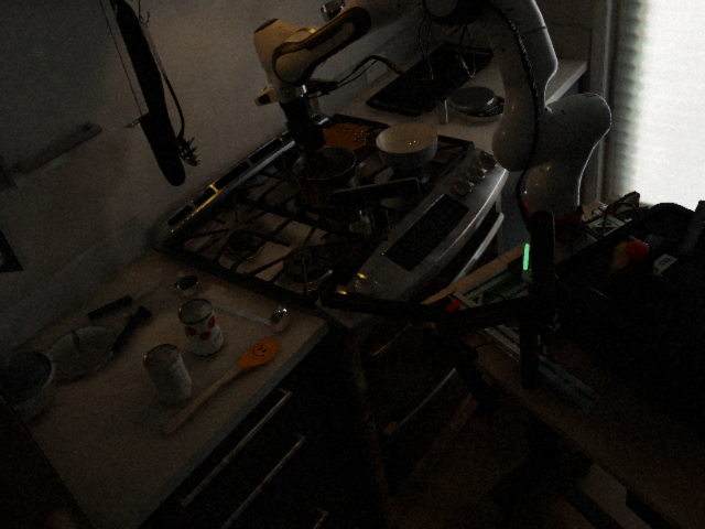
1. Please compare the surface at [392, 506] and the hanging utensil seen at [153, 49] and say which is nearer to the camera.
Going with the hanging utensil seen at [153, 49].
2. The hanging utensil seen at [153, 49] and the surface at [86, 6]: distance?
Approximately 17 cm.
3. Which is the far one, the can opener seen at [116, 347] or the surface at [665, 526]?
Looks like the can opener seen at [116, 347].
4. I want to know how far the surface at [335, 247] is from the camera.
The camera is 195 cm from the surface at [335, 247].
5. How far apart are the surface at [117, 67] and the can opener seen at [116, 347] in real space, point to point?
Close to 64 cm.
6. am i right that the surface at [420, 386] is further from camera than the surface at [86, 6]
Yes.
